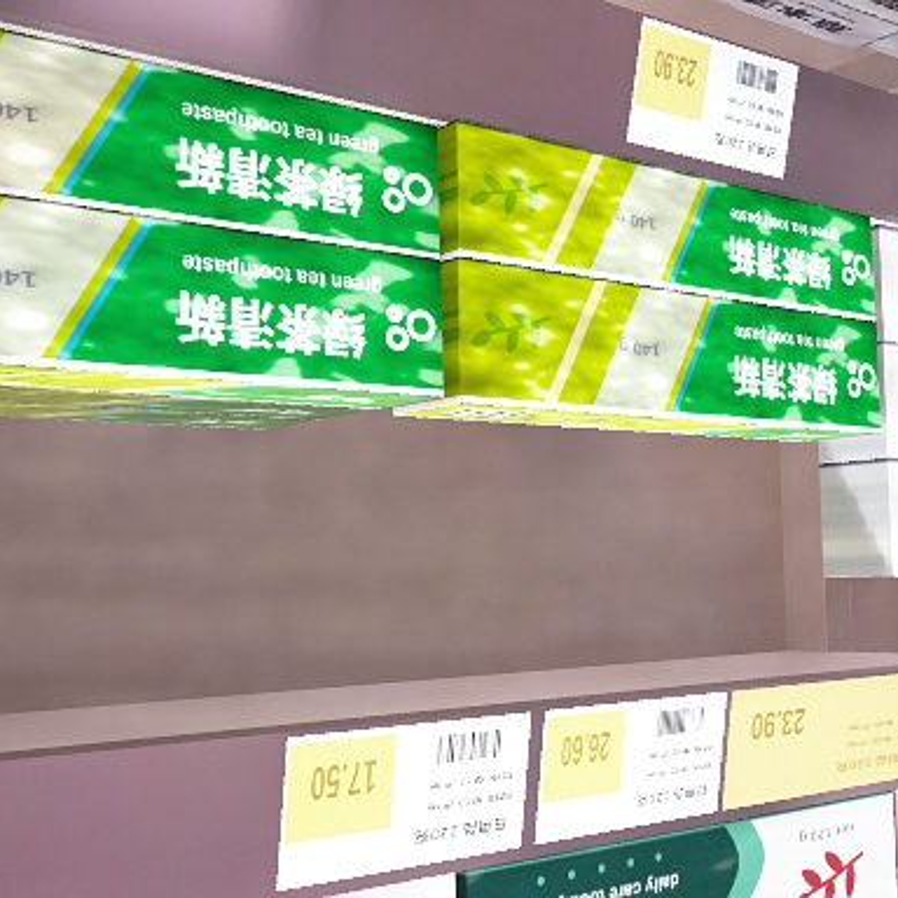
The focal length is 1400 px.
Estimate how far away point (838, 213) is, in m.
0.58
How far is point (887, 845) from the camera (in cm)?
57.2
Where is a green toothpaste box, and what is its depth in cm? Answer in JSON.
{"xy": [719, 351], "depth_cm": 52.9}
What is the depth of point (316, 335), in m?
0.43
